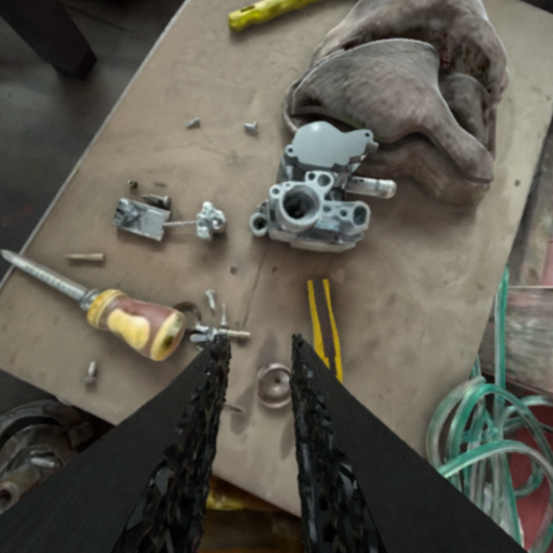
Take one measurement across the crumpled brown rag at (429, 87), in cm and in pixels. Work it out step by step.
Actual size ≈ 13.9 cm
Opposite edges: (320, 43), (496, 114)
Apparent size = √((496 − 320)² + (114 − 43)²) = 190 px
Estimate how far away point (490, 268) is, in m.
0.202
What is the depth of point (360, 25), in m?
0.182
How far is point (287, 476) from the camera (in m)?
0.173
